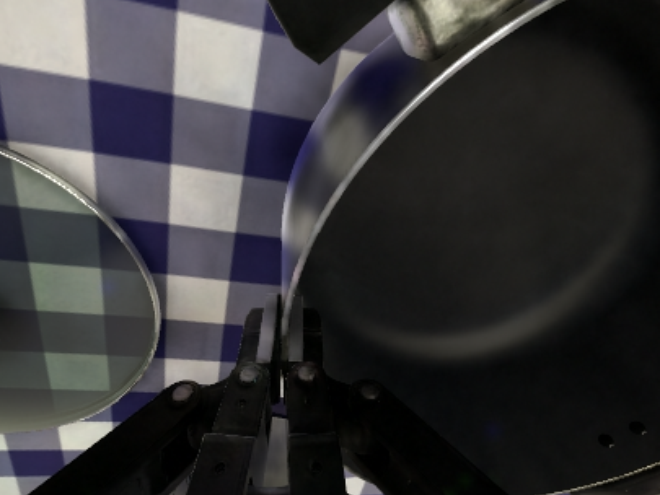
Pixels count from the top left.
Prompt: Pick the farther one: pixel column 103, row 420 or the glass pot lid at column 22, row 277. Answer in a sentence.
Response: That's pixel column 103, row 420.

Prompt: How far is it from the glass pot lid at column 22, row 277 over to pixel column 448, row 318? Tell me briefly.
Response: Best guess: 275 mm.

Prompt: Pixel column 271, row 336 — depth? Answer in a sentence.
Response: The depth is 132 mm.

Prompt: How far away does pixel column 494, row 199 sit from the point where this was shot? Tell me briefly.
Response: Roughly 237 mm.

Prompt: Tell me how far into the scene pixel column 448, row 318 sits, measured from the camera. Tell me briefly.
Response: Roughly 284 mm.

Prompt: quick q: pixel column 507, row 393 farther from cam than pixel column 300, row 95? Write 1 for yes and 0 for no.
Response: 1

Prompt: Please report the distance between the lens and pixel column 453, row 430. Tell me briefly.
Response: Somewhere near 245 mm.

